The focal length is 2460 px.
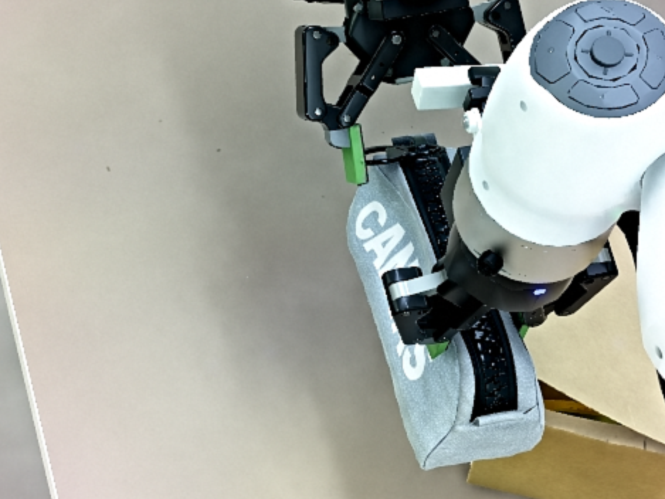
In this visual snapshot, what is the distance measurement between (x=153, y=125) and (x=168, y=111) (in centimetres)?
1.8

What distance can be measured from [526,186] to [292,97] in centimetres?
69.3

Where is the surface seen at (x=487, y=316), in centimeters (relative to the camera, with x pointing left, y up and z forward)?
(-9.3, -4.0, 147.8)

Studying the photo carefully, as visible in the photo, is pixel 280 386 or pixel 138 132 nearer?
pixel 280 386

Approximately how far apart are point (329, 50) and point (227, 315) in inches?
12.63

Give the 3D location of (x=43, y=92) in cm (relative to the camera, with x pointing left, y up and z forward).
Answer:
(22.4, 12.1, 190.4)

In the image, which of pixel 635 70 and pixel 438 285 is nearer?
pixel 635 70

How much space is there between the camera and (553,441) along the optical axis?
5.407ft

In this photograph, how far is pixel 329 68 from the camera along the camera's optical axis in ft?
6.37

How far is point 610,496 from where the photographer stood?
66.14 inches

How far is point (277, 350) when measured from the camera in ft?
5.79

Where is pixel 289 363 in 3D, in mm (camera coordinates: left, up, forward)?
(30, -82, 1759)

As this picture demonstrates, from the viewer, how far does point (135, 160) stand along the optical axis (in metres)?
1.87

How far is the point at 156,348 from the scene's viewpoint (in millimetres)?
1759

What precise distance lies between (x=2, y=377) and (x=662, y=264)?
1.69 meters

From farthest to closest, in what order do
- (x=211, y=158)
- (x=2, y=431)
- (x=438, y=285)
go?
1. (x=2, y=431)
2. (x=211, y=158)
3. (x=438, y=285)

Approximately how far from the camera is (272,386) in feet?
5.73

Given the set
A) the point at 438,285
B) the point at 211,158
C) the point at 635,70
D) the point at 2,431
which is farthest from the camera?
the point at 2,431

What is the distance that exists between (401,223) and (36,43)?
485mm

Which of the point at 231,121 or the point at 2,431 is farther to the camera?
the point at 2,431

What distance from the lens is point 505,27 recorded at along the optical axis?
1546 millimetres

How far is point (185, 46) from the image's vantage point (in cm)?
194.6

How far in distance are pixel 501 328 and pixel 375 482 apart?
10.27 inches
